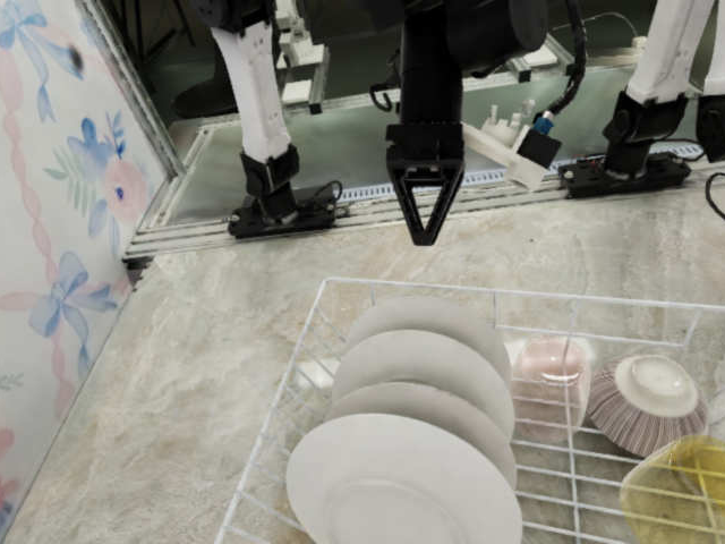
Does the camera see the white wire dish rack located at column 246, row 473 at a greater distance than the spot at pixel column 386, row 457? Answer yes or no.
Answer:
Yes
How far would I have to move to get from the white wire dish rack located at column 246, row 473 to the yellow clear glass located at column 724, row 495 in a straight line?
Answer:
Roughly 366mm
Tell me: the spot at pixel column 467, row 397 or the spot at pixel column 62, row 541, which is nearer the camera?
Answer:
The spot at pixel column 467, row 397
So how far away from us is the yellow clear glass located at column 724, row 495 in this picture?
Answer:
Roughly 306mm
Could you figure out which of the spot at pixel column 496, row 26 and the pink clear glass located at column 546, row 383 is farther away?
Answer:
The pink clear glass located at column 546, row 383
